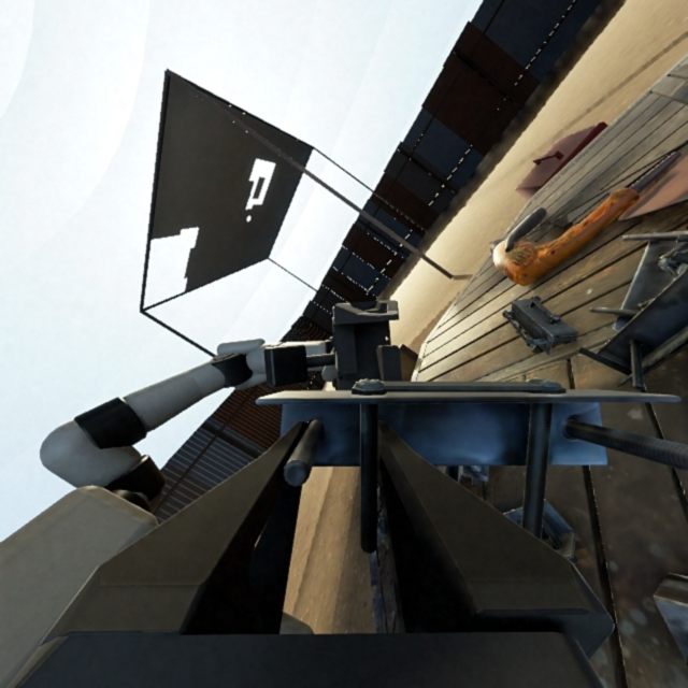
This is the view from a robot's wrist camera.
The z-distance from the camera to the spot at pixel (410, 429) is twelve centimetres.
The grey bracket near (503, 412) lies at roughly twelve centimetres from the camera.
Of the spot at pixel (522, 405) and the steel bracket near (649, 330), the one sitting further away is the steel bracket near (649, 330).
The range from the camera to the spot at pixel (86, 440) is thirty-eight centimetres.
The spot at pixel (33, 538) sits twenty-eight centimetres from the camera.
The spot at pixel (649, 283) is at a depth of thirty centimetres.
Going straight from the steel bracket near (649, 330) to the grey bracket near (503, 412) covers twenty-seven centimetres.
